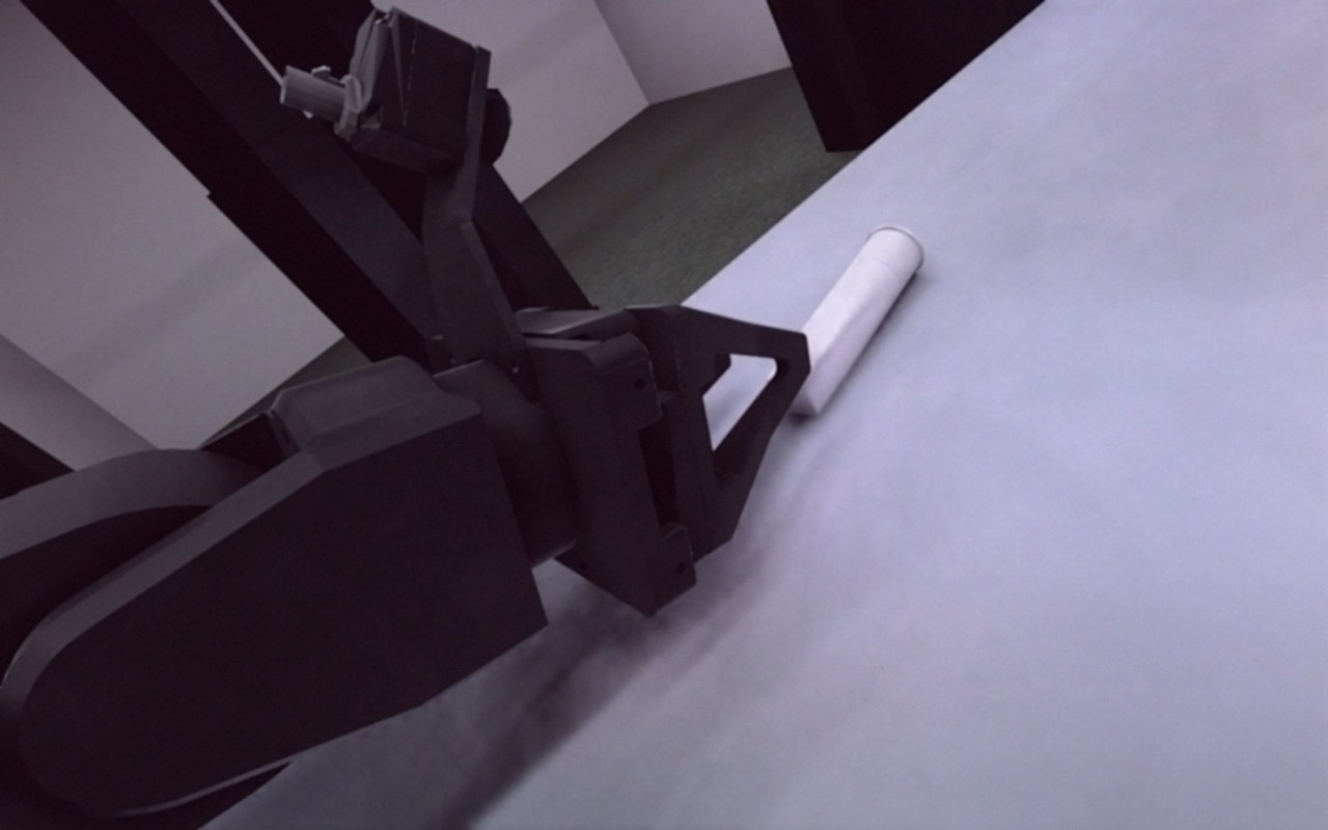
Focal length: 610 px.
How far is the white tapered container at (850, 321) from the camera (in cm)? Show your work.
Actual size ~ 2.4 cm
Edges: (821, 302), (871, 336)
Size in pixels = sqrt((871 - 821)**2 + (336 - 302)**2) = 60 px
Distance from the camera = focal length * actual size / size in pixels = 610 * 2.4 / 60 = 24.4 cm
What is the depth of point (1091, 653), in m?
0.131
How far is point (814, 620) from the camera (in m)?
0.169
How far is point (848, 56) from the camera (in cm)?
158.5
